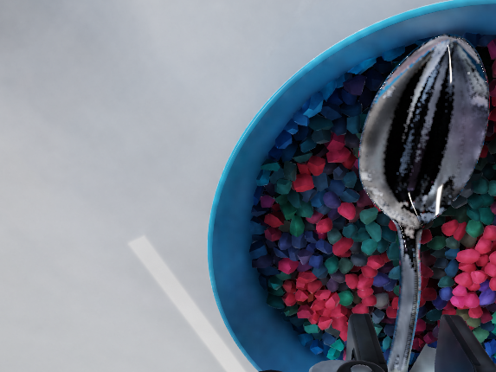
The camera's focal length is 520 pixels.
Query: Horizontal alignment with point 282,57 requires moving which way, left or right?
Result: I'm going with left.
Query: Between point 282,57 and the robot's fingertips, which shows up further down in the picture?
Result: The robot's fingertips are further down in the picture.
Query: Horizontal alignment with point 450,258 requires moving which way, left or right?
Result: I'm going with right.
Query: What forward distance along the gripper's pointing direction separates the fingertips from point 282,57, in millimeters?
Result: Around 76 mm to go.
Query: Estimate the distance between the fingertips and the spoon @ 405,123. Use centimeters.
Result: 7.6 cm, roughly.
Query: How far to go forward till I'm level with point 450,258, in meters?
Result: 0.053 m from the fingertips.
